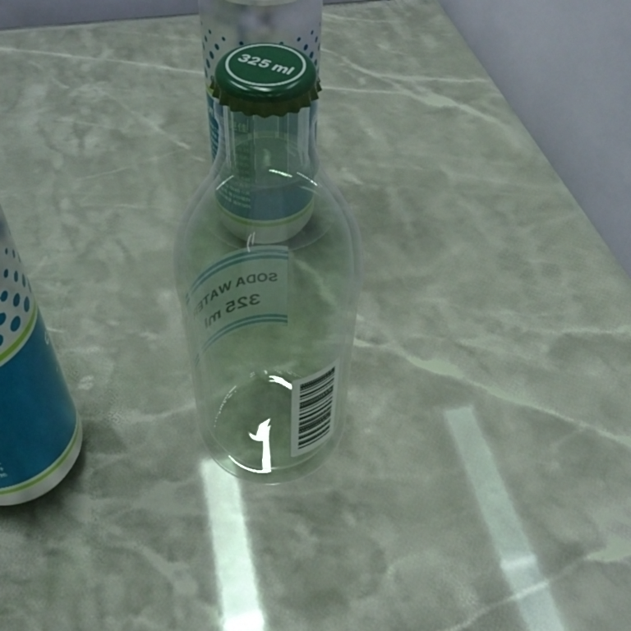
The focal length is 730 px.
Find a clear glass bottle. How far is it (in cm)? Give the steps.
Pixel: (290, 336)
Edges: (183, 322), (355, 322)
Apparent span = 355 - 183 = 172 px
Real span: about 5.6 cm
Depth = focal length * real span / apparent span = 730 * 5.6 / 172 = 23.8 cm
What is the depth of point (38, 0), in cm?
55.4
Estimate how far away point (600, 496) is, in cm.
29.8
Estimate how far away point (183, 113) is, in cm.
46.7
